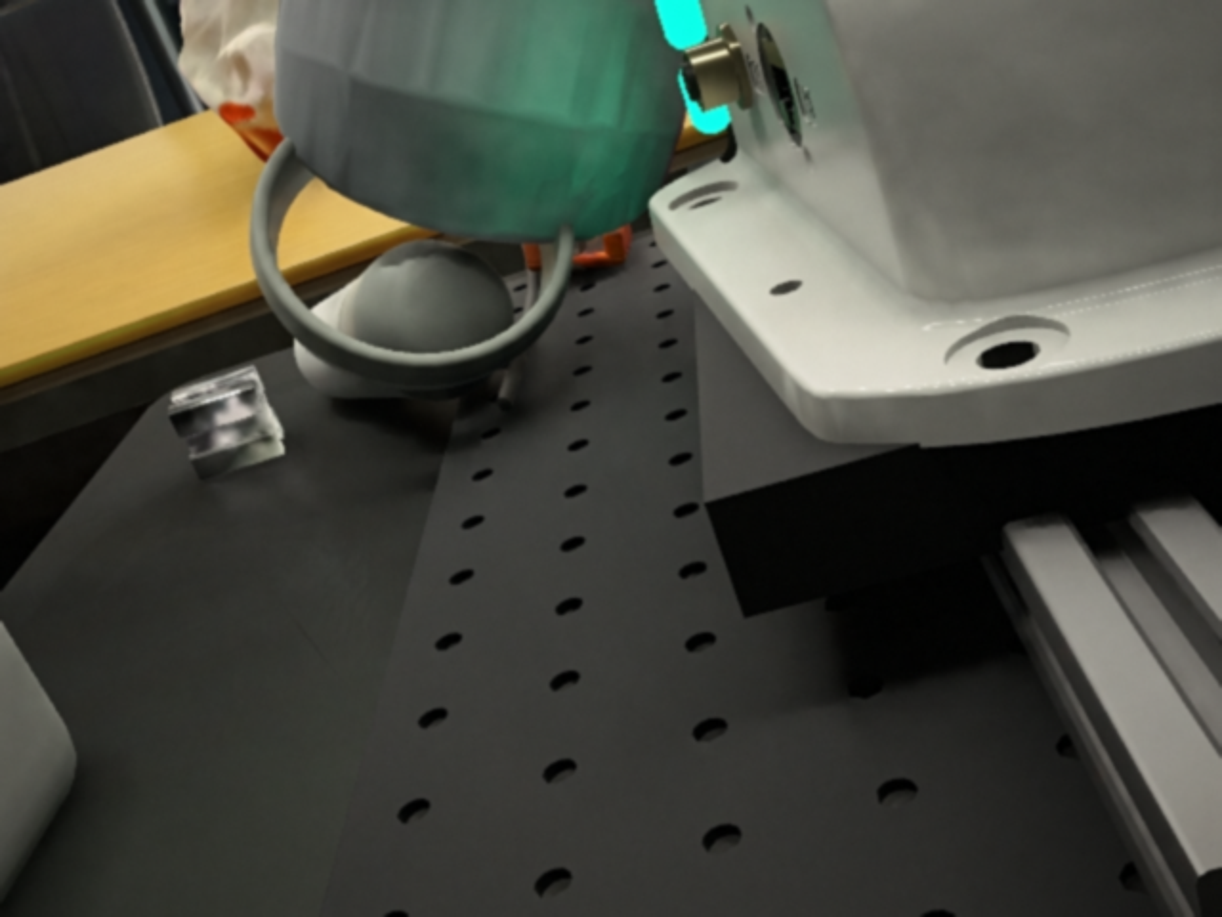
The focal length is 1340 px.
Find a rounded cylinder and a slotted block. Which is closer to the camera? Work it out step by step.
Rounded cylinder: at (463, 331), depth ≈ 36.3 cm
Slotted block: at (218, 421), depth ≈ 41.9 cm
Depths: 36.3 < 41.9
Closer to the camera: rounded cylinder
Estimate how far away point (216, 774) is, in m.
0.27
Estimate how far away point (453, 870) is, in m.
0.20
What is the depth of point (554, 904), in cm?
18.9
